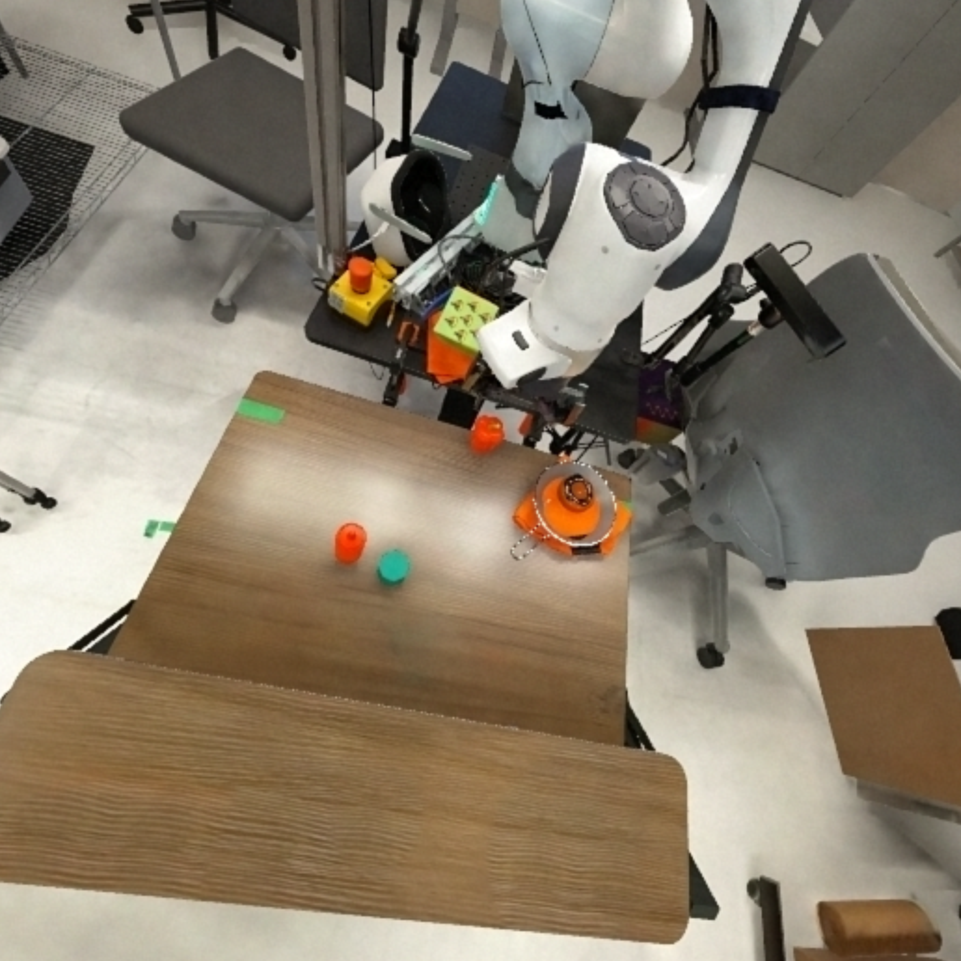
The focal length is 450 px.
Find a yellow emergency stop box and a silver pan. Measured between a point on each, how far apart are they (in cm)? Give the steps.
Yellow emergency stop box: pixel (358, 304), depth ≈ 71.5 cm
Silver pan: pixel (602, 490), depth ≈ 72.8 cm
Offset across the image ≈ 48.6 cm
Depth offset = 72.8 - 71.5 = 1.3 cm
Distance = √(offset across the image² + depth offset²) = √(48.6² + 1.3²) = 48.6 cm
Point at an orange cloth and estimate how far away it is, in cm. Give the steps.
Position in the image: (582, 527)
Edge pixels: (542, 496), (595, 525)
Size in the image = √((595 - 542)² + (525 - 496)²) = 60 px
Real size ≈ 9.5 cm
Distance = focal length · real size / size in the image = 450 · 9.5 / 60 = 71.2 cm
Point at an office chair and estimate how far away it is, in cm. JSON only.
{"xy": [248, 121], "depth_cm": 118.7}
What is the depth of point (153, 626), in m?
0.517
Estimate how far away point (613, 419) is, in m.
0.828
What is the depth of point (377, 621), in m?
0.584
